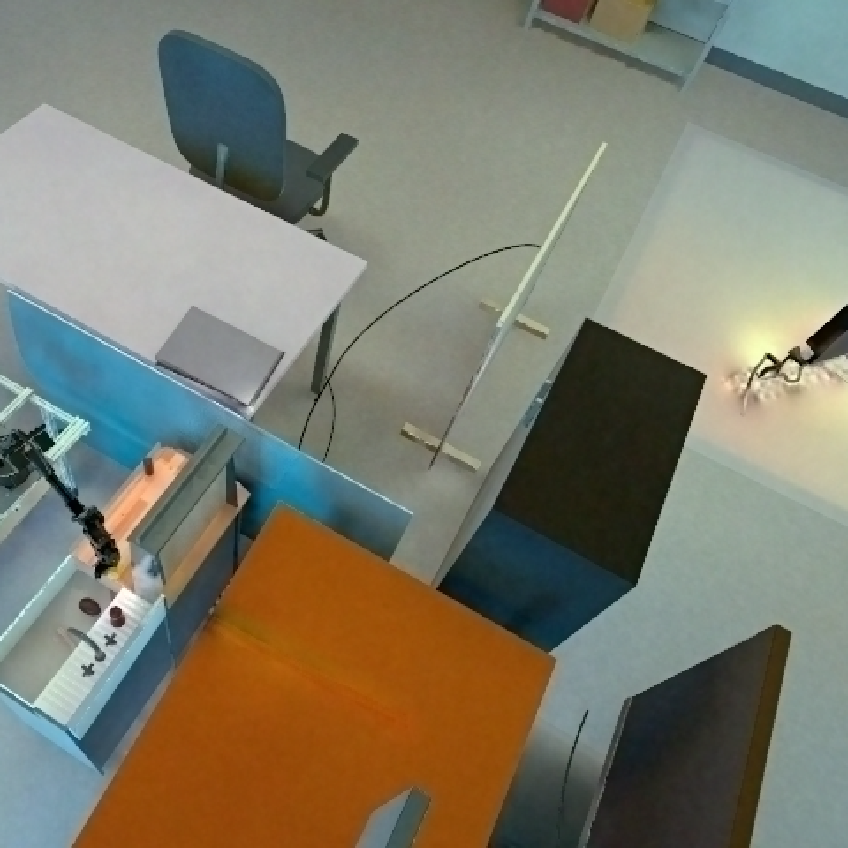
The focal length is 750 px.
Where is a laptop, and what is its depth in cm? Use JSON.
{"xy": [212, 363], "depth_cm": 209.2}
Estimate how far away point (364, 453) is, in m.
2.834
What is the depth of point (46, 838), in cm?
205.5
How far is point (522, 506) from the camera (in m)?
1.724
